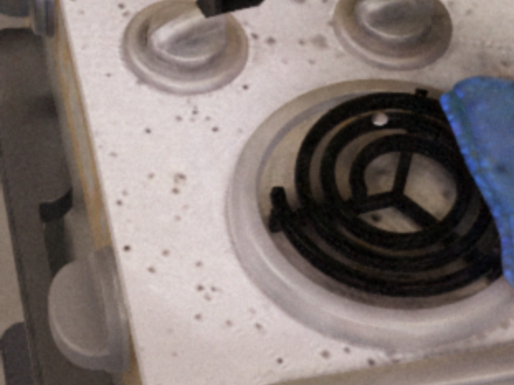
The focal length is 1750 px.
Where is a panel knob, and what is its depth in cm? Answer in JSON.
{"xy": [73, 334], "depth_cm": 72.5}
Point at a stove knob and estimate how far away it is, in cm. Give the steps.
Location: (177, 30)
Opposite edges: (147, 35), (227, 35)
Size in pixels = 227 - 147 = 80 px
Real size ~ 3.5 cm
Distance from the camera = focal length * real size / size in pixels = 1750 * 3.5 / 80 = 76.6 cm
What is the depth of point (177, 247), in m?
0.695
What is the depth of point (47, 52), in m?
0.905
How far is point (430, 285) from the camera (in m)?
0.679
